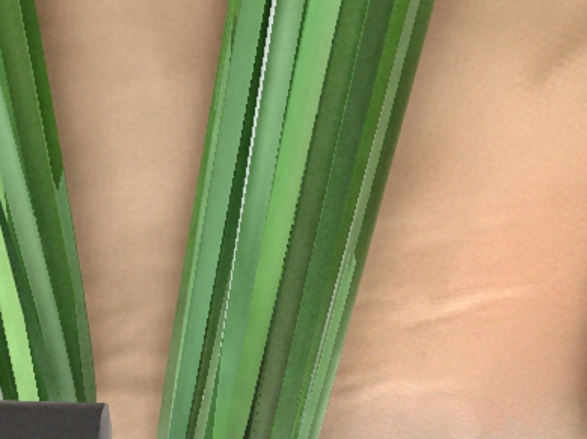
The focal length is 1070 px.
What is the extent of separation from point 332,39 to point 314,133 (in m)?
0.021

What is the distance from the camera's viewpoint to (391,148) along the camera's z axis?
0.220 m

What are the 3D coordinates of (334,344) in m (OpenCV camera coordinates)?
(0.010, 0.030, 0.256)

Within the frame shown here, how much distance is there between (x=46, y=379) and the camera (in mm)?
255

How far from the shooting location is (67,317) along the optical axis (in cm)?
25.0

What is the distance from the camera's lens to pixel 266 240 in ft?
0.743

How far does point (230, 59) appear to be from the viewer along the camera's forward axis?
0.211 metres

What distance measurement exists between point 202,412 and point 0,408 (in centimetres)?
19.0

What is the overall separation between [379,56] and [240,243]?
2.14 inches

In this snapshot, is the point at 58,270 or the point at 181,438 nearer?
the point at 58,270

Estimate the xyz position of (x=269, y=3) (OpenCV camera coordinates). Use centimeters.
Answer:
(-0.4, -4.0, 19.7)

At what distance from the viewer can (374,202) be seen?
22.9 cm

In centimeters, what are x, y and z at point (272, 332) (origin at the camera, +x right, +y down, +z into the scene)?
(-0.5, 2.6, 24.4)

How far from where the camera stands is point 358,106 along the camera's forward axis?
8.06 inches

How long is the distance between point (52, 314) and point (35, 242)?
0.074ft

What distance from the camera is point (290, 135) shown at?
0.684ft

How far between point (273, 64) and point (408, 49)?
0.026 meters

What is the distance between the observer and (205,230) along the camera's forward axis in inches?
9.14

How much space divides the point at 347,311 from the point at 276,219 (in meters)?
0.039
